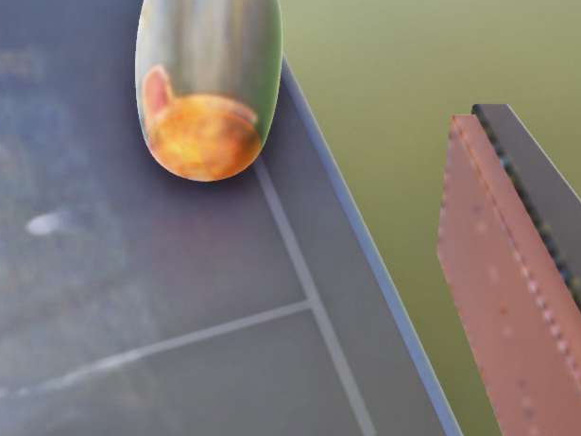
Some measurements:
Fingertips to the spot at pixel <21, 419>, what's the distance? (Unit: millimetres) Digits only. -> 114
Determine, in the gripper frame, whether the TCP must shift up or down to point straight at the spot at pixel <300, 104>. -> down
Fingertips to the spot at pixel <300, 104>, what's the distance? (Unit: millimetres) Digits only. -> 144
